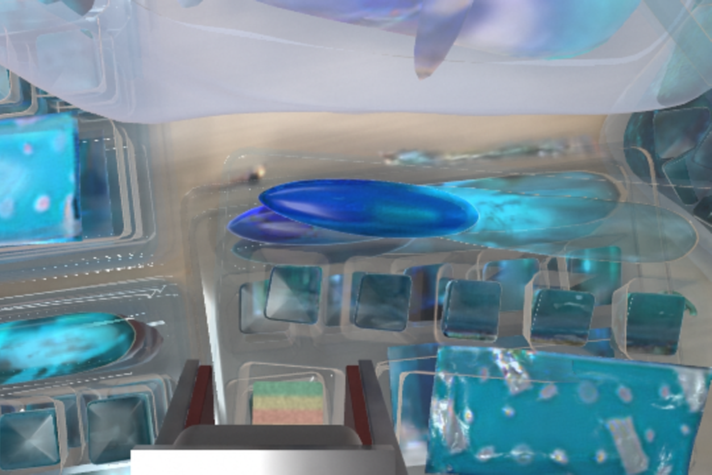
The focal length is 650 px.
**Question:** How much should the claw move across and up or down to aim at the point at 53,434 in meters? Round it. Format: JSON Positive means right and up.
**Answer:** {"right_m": -0.07, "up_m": -0.02}

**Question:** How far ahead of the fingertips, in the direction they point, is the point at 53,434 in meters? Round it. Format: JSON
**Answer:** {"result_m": 0.02}

